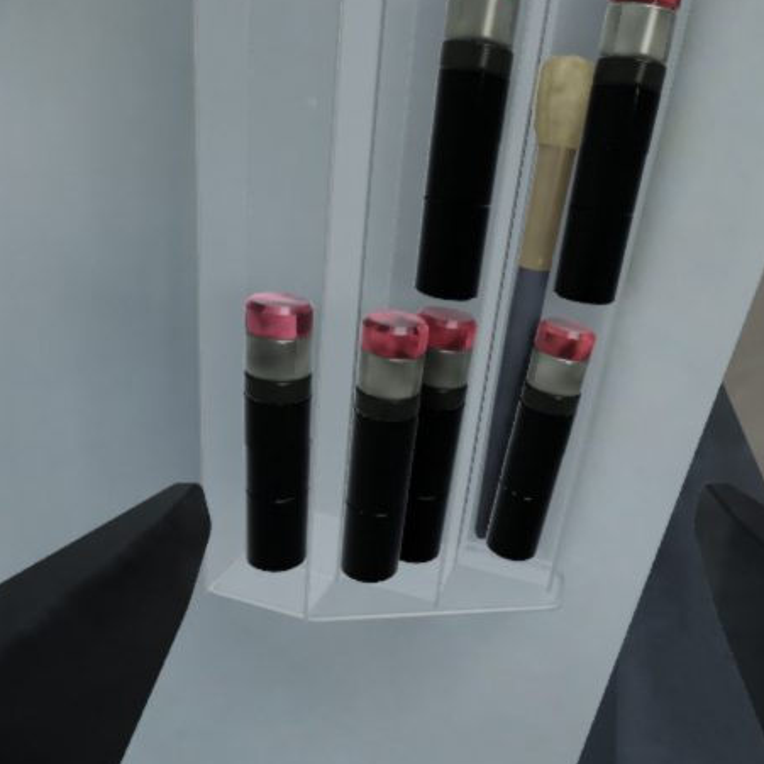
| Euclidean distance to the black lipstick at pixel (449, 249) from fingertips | 83 millimeters. |
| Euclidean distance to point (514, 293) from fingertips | 100 millimeters. |
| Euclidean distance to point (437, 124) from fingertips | 101 millimeters. |
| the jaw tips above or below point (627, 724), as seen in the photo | Above. |
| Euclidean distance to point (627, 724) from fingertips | 252 millimeters. |
